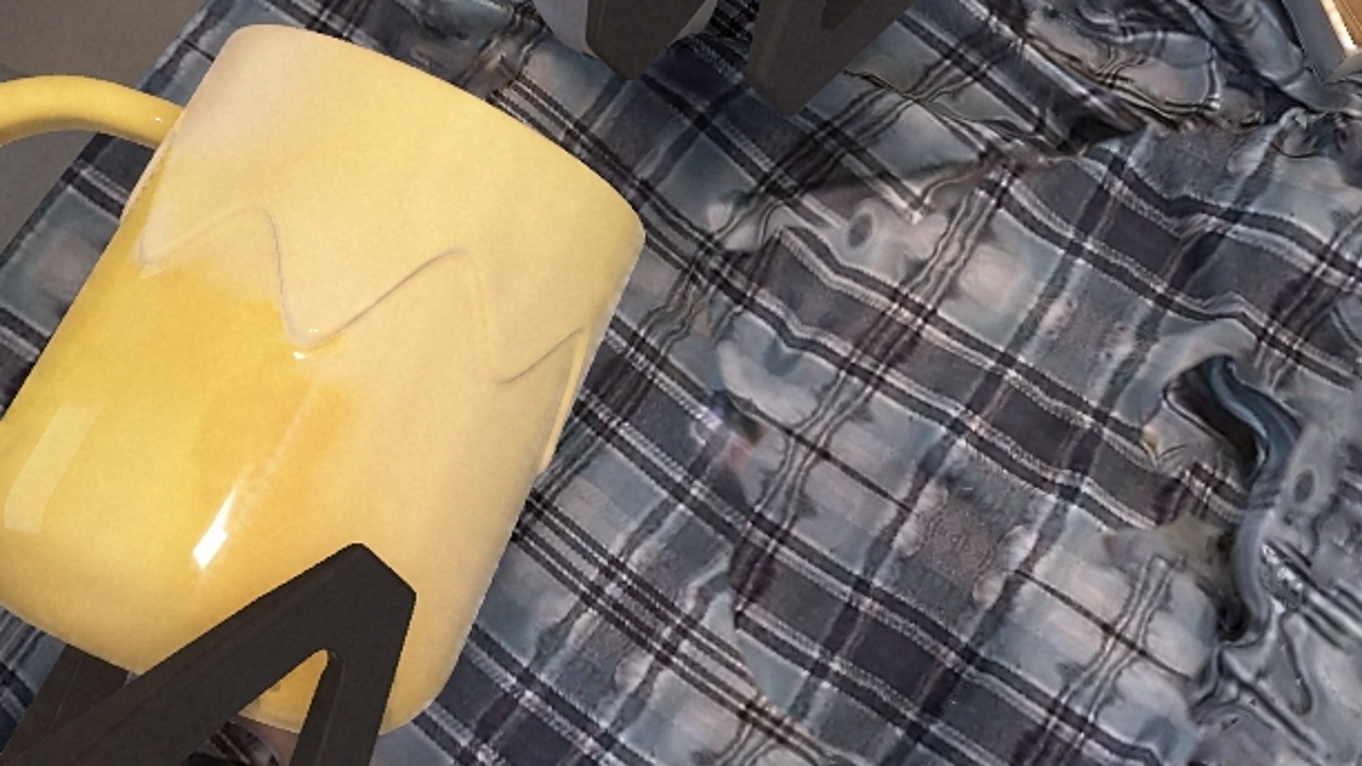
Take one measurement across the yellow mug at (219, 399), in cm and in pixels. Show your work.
Actual span ~ 9.9 cm
Opposite edges: (107, 661), (371, 50)
Span in pixels = sqrt((371 - 107)**2 + (661 - 50)**2) = 666 px
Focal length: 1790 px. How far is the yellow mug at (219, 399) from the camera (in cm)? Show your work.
Depth = focal length * actual span / span in pixels = 1790 * 9.9 / 666 = 26.6 cm
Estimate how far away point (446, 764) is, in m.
0.561
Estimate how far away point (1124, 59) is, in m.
0.644
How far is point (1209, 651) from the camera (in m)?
0.577
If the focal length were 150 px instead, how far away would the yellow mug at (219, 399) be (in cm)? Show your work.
Depth = focal length * actual span / span in pixels = 150 * 9.9 / 666 = 2.2 cm
